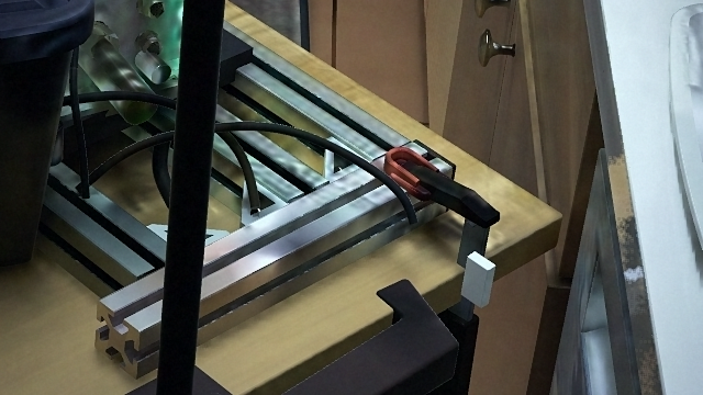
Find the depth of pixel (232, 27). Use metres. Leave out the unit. 1.57
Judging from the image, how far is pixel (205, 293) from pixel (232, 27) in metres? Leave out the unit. 0.30
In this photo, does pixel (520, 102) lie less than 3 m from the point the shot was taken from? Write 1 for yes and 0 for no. 1
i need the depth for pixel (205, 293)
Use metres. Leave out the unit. 1.33
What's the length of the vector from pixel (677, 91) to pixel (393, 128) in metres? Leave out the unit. 0.36
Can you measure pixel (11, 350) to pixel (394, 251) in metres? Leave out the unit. 0.27
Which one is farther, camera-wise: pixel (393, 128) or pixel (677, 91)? pixel (393, 128)
